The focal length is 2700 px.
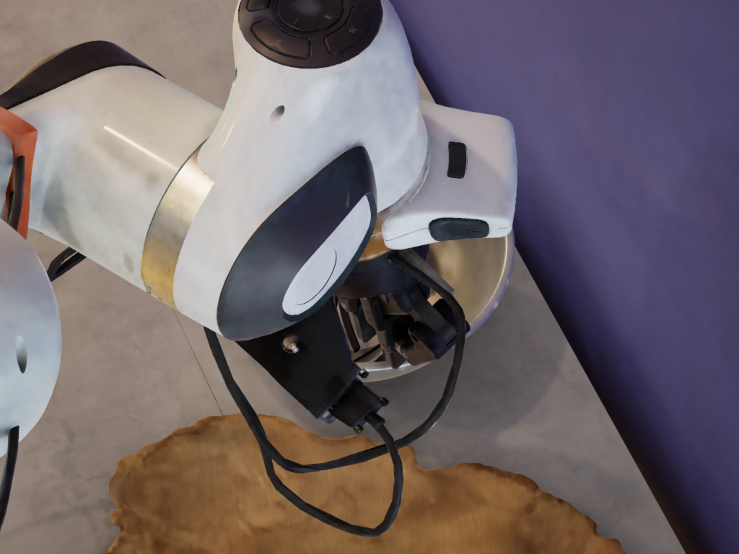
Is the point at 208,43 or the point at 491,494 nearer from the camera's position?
the point at 491,494

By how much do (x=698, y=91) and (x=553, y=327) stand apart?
0.296 metres

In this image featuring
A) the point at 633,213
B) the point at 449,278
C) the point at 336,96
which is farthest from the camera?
the point at 449,278

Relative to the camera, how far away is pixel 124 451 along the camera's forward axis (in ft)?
5.394

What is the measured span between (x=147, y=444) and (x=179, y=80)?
314mm

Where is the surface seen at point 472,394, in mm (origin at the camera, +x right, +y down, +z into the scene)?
(64, 73, 1683)

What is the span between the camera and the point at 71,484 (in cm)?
162.9

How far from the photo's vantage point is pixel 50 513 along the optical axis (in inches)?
63.68

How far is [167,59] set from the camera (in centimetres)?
181.5

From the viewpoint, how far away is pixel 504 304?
172.2 cm

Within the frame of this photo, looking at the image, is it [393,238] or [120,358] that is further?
[120,358]

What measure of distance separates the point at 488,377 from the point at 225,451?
18.7 centimetres

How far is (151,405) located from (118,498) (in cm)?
11.0

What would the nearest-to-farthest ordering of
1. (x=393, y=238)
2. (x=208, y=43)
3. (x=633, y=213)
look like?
1. (x=393, y=238)
2. (x=633, y=213)
3. (x=208, y=43)

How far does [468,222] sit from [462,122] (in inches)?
2.22

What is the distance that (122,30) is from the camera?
1826 mm

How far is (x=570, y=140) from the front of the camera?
164.6cm

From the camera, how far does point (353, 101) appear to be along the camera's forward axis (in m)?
1.276

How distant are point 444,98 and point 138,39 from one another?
210 mm

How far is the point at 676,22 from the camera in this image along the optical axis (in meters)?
1.452

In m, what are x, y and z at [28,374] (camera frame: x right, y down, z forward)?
(-0.138, 0.039, 1.090)

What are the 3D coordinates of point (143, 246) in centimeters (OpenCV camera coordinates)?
(-10.7, -1.5, 128.3)
